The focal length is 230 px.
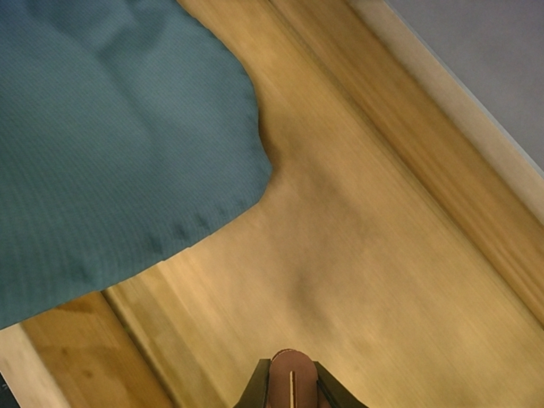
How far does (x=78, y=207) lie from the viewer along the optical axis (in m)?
0.071

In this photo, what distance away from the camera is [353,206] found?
0.148 metres

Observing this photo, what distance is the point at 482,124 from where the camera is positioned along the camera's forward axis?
0.107m

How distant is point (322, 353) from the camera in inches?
5.40

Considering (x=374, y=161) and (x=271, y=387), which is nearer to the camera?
(x=271, y=387)

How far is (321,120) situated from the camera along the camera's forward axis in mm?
155

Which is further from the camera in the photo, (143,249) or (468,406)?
(468,406)

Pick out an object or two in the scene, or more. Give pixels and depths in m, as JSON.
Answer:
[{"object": "pink clothes peg", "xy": [309, 398], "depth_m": 0.078}]

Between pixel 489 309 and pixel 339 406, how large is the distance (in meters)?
0.141

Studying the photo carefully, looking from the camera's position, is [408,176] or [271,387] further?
[408,176]

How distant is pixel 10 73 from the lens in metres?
0.105

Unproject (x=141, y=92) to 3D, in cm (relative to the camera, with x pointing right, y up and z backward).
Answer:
(-7.0, 5.9, -12.4)

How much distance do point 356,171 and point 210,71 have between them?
10.7 centimetres

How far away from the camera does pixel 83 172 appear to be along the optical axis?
0.282 feet

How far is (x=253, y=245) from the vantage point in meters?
0.144

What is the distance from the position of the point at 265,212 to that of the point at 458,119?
107mm

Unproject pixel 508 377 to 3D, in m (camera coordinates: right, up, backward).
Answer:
(0.139, -0.102, -0.137)

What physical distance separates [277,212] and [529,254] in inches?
5.13
